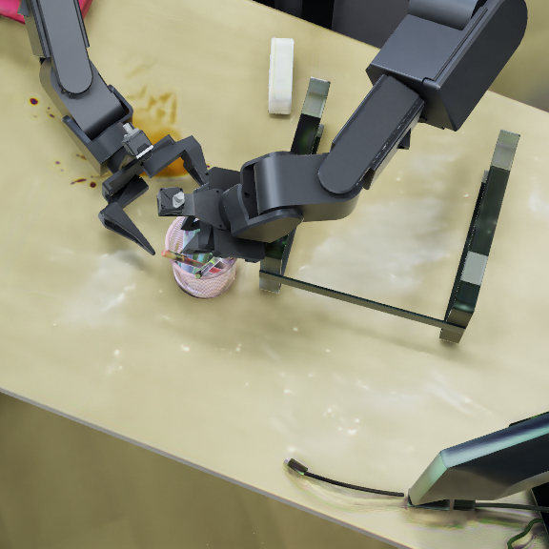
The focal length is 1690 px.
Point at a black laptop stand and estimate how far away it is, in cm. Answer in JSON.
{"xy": [469, 274], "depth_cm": 197.9}
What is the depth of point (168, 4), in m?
2.210
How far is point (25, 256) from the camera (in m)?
2.092
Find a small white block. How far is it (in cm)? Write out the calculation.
Pixel: (275, 71)
Edges: (279, 113), (282, 38)
Size in pixels = √((282 − 279)² + (113 − 38)²) = 75 px
Physical size ≈ 9.5 cm
Depth = focal length × physical size / size in pixels = 1690 × 9.5 / 75 = 214.1 cm
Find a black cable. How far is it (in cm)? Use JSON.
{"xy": [467, 505], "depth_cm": 202.2}
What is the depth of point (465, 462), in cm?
165.4
